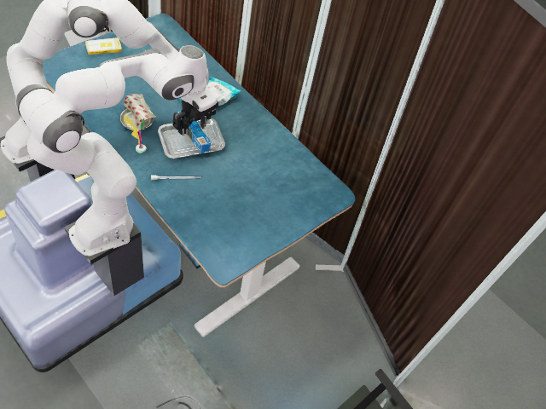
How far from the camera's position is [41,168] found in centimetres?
243.4

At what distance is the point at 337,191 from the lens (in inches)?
97.75

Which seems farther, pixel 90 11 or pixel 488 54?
pixel 90 11

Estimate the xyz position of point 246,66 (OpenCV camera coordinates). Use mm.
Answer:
(-121, -644, 2925)

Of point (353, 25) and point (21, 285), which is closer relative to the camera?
point (353, 25)

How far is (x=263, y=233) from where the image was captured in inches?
91.26

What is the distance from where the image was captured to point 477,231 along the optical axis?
2073 millimetres

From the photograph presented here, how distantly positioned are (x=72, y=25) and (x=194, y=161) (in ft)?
2.372

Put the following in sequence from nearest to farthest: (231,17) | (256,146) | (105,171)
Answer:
(105,171) → (256,146) → (231,17)

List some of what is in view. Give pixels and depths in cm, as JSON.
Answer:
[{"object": "beige wrapped package", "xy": [137, 105], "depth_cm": 253.8}, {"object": "blue cookie box", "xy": [194, 130], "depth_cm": 248.8}, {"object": "yellow box", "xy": [113, 48], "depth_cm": 278.2}]

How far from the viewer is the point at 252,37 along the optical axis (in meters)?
2.767

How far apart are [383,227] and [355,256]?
0.367 meters

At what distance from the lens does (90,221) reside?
2.120 meters

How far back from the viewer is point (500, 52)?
5.772ft

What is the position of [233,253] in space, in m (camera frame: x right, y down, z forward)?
(-0.142, 0.175, 2.251)

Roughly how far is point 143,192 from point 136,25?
622mm

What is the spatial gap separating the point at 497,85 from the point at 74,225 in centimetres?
145.6

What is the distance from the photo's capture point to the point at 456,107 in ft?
6.520
